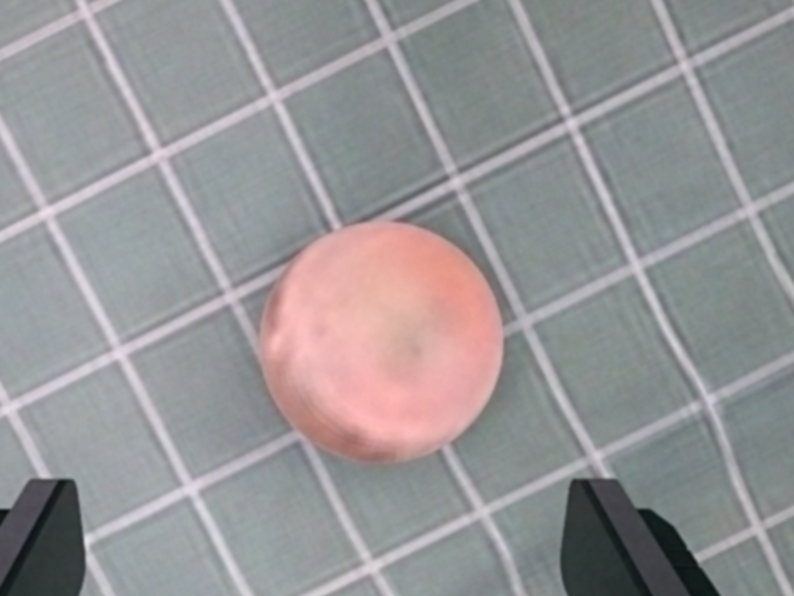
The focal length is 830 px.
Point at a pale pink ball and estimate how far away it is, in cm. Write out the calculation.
Pixel: (341, 335)
Opposite edges: (259, 342), (502, 342)
Apparent size = 502 - 259 = 243 px
Real size ≈ 6.1 cm
Depth = focal length · real size / apparent size = 830 · 6.1 / 243 = 20.8 cm
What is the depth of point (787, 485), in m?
0.262
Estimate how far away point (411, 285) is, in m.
0.195
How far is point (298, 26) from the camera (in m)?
0.248
